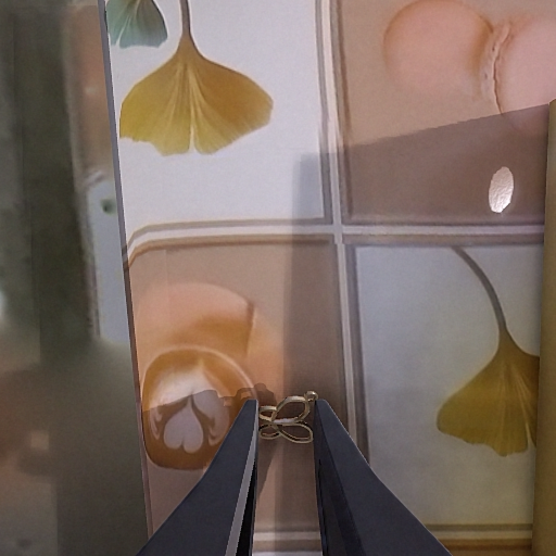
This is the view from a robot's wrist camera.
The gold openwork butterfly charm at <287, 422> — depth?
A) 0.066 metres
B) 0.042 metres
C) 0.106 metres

C) 0.106 metres

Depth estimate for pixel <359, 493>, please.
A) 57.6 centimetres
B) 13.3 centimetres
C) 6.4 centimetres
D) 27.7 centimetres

C) 6.4 centimetres

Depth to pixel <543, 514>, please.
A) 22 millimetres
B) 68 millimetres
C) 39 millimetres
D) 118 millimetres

D) 118 millimetres

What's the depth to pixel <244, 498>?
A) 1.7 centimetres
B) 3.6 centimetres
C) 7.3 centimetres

C) 7.3 centimetres

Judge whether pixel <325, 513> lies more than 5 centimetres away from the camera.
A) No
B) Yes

B) Yes

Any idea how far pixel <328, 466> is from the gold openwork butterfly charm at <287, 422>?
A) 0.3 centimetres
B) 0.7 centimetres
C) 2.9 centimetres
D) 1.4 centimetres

C) 2.9 centimetres

